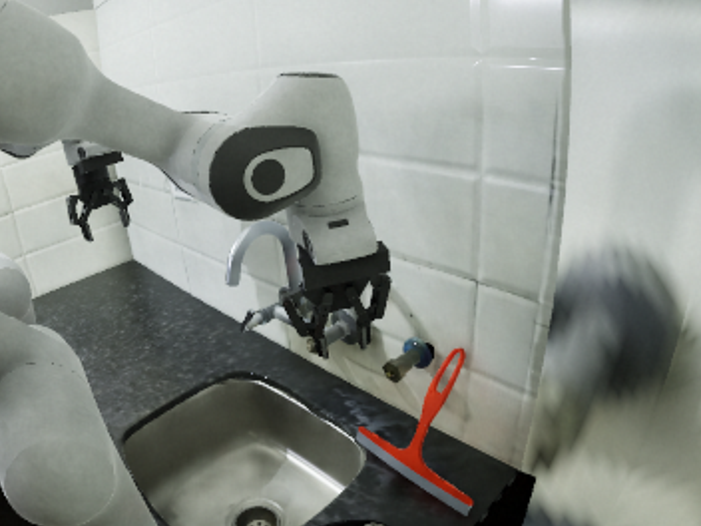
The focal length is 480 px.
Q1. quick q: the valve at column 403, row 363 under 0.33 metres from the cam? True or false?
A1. false

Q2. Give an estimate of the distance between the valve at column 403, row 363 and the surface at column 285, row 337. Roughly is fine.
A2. The distance of the valve at column 403, row 363 from the surface at column 285, row 337 is about 0.40 metres.

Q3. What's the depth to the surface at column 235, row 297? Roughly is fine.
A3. In this image, the depth of the surface at column 235, row 297 is roughly 1.16 metres.

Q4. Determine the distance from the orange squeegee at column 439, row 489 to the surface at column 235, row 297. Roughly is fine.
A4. A straight line from the orange squeegee at column 439, row 489 to the surface at column 235, row 297 would be 0.70 metres long.

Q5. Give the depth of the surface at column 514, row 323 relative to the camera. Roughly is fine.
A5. As far as I can tell, the surface at column 514, row 323 is 0.62 metres from the camera.

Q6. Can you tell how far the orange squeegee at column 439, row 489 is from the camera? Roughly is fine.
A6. The camera sees the orange squeegee at column 439, row 489 at a depth of 0.66 metres.

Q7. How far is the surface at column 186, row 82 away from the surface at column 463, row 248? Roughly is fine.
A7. A straight line from the surface at column 186, row 82 to the surface at column 463, row 248 would be 0.76 metres long.

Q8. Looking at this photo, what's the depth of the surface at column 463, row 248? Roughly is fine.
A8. The photo places the surface at column 463, row 248 at a depth of 0.64 metres.

